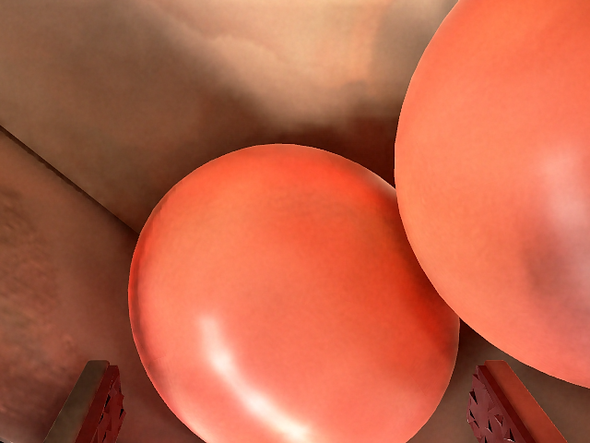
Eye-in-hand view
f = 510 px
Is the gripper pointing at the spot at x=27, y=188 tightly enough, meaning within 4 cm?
no

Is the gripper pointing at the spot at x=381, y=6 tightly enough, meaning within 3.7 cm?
no

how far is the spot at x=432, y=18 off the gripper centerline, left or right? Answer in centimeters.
3.2 cm to the right

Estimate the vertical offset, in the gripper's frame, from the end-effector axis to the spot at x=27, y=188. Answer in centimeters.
3.8 cm up

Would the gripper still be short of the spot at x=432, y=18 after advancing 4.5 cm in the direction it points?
no

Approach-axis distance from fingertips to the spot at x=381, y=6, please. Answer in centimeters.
2.9 cm

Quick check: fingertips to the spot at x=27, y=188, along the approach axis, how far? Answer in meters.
0.045 m

